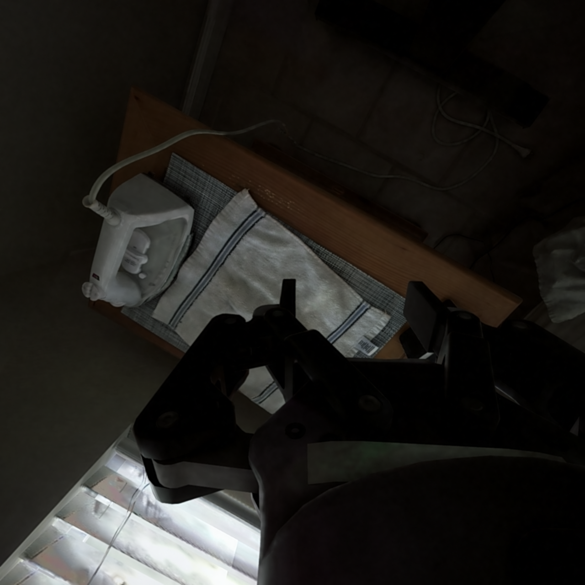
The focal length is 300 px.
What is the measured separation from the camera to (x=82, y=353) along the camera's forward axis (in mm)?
601

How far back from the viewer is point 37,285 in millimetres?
687

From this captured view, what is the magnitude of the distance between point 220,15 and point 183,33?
5.72 inches

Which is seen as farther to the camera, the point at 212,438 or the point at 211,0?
the point at 211,0

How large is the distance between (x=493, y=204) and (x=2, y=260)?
1340mm

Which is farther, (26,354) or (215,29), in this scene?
(215,29)

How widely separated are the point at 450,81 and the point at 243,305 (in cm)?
75.4

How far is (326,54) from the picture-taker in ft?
2.873

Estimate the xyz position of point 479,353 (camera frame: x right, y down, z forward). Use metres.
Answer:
(0.057, 0.019, 0.091)

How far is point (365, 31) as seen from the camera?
0.728 metres

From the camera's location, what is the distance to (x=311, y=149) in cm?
97.8

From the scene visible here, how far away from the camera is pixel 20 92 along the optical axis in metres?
0.547

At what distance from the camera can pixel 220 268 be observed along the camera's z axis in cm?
50.0

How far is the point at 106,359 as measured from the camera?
0.617m

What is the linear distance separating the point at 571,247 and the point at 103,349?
3.140ft

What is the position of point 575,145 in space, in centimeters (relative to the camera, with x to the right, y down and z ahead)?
(79.5, -41.3, 83.3)

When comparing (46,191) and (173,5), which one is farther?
(173,5)
